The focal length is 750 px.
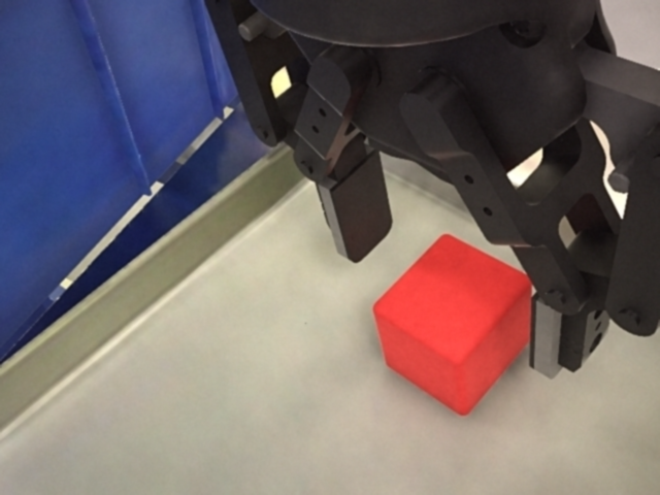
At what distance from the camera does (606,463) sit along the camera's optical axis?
0.230 m

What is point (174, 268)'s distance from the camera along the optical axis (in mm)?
308

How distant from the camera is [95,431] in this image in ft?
0.892

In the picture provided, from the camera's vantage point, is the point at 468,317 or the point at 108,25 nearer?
the point at 468,317

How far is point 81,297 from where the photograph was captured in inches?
12.64

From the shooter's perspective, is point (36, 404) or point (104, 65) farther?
point (104, 65)

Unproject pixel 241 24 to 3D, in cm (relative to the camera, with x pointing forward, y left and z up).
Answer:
(19.9, 2.4, 6.0)

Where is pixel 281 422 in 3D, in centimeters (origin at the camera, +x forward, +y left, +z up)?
(26.0, 1.7, -6.1)

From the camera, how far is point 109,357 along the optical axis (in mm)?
293

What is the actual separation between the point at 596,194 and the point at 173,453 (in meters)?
0.167

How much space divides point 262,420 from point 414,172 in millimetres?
126

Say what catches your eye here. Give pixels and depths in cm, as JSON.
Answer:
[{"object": "red block", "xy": [462, 296], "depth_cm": 23.5}]

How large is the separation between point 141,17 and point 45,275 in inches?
4.77

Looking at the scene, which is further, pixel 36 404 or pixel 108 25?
pixel 108 25

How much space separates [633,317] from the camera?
0.163 metres

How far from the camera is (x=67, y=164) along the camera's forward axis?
316 millimetres

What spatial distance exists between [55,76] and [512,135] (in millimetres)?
203

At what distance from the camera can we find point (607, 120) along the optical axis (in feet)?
0.467
